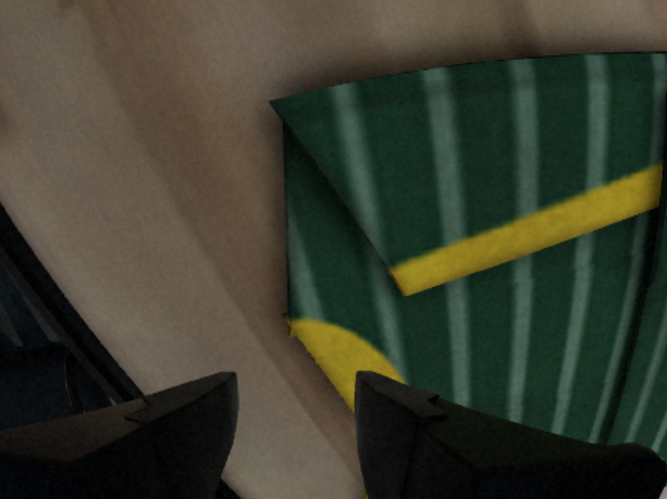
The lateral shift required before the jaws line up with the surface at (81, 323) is 0.091 meters left.
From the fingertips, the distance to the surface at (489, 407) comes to 0.124 meters.
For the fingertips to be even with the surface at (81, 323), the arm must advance 0.059 meters.
